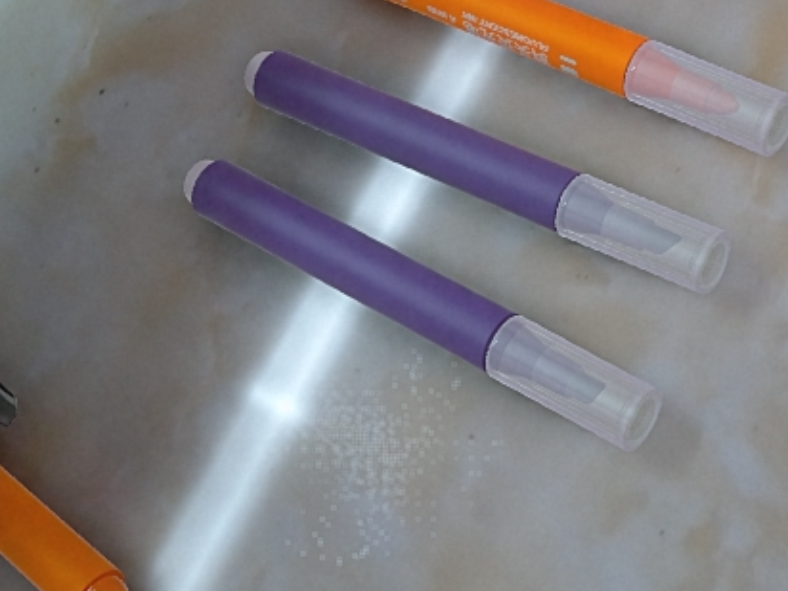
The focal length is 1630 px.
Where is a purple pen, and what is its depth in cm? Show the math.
Position in the image: (301, 98)
Edges: (397, 162), (420, 107)
Size in pixels = √((420 − 397)² + (162 − 107)²) = 60 px
Actual size ≈ 1.4 cm
Distance = focal length × actual size ÷ size in pixels = 1630 × 1.4 ÷ 60 = 38.0 cm
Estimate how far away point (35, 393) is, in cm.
41.5
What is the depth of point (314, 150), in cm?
41.5
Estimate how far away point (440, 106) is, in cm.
40.7
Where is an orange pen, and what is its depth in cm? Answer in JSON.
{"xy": [73, 588], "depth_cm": 36.9}
